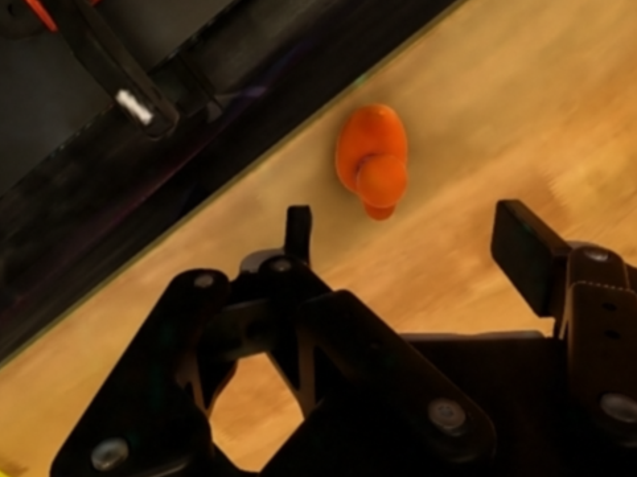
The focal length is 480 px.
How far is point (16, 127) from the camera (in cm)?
26.1
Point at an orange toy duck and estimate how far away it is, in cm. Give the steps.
Pixel: (381, 136)
Edge pixels: (371, 104), (371, 217)
Span in the image = 217 - 104 = 113 px
Physical span: about 5.4 cm
Depth = focal length * physical span / span in the image = 480 * 5.4 / 113 = 22.9 cm
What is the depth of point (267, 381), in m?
0.32
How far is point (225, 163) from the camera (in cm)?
102.9
